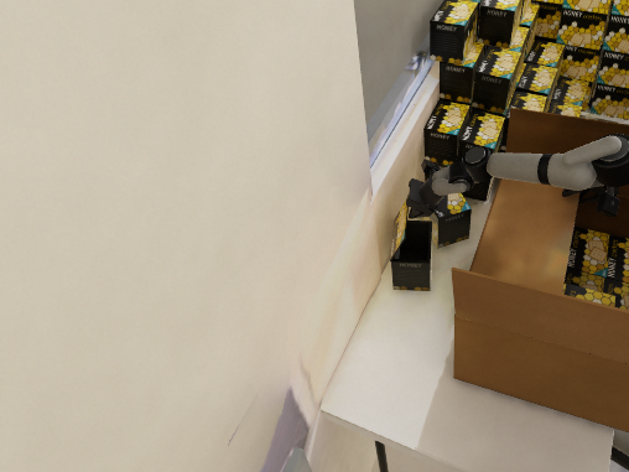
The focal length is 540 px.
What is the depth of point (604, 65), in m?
1.84
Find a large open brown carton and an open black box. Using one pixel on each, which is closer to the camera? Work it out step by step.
Large open brown carton: at (492, 307), depth ≈ 99.6 cm
Open black box: at (405, 275), depth ≈ 139.6 cm
Compare the depths: 99.6 < 139.6
Closer to the camera: large open brown carton
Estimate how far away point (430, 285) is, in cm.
141.6
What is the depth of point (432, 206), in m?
1.28
